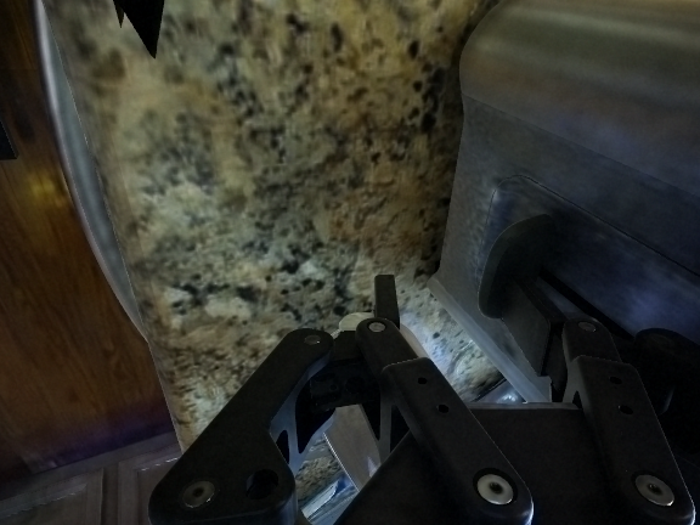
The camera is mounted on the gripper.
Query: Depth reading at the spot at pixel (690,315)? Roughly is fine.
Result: 4in
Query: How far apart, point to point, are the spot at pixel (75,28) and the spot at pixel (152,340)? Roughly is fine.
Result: 6in
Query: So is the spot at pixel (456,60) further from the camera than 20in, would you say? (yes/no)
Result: No
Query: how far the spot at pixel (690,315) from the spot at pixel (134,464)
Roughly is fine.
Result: 66in
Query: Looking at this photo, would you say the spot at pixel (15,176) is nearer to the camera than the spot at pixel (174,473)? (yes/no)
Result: No
